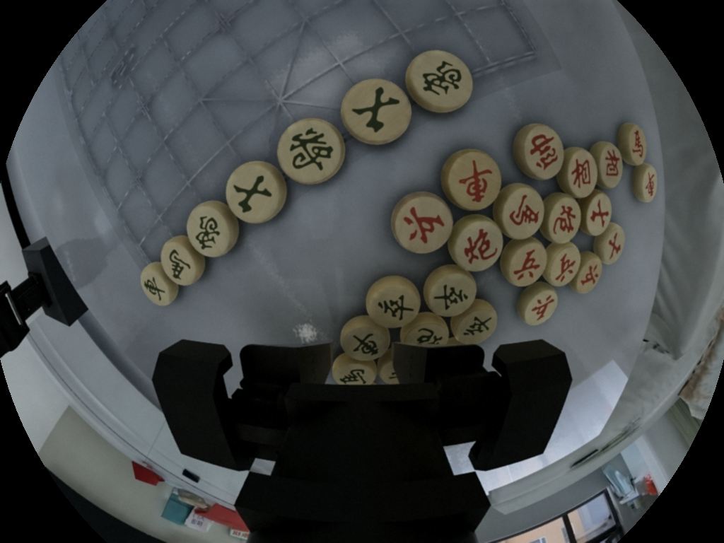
In this picture, how far from the camera is the surface at [482, 373]?
1) 17.6 centimetres 2) 4.5 centimetres 3) 8.9 centimetres
3
Check if the surface at [439, 76] is closer to camera than the surface at [573, 244].
1) Yes 2) No
1
how far away is the surface at [192, 443] from the camera in this shot
1) 7.9 centimetres 2) 2.6 centimetres 3) 13.7 centimetres 4) 4.5 centimetres
1
